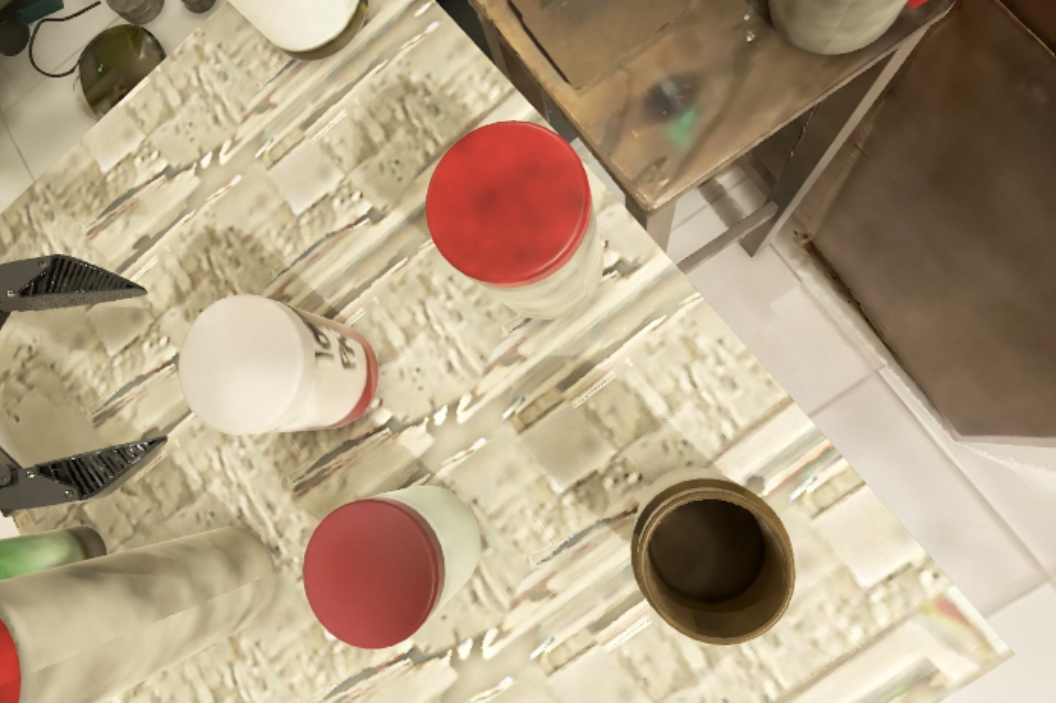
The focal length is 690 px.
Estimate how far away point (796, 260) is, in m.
1.26
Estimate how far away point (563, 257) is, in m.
0.38
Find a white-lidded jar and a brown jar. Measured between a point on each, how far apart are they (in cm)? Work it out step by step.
White-lidded jar: at (280, 375), depth ≈ 44.4 cm
Brown jar: at (688, 516), depth ≈ 43.5 cm
Difference in the image plane ≈ 27.6 cm
Depth difference = 44.4 - 43.5 = 0.9 cm
Total distance = √(difference in the image plane² + depth difference²) = √(27.6² + 0.9²) = 27.6 cm
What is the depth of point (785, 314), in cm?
124.7
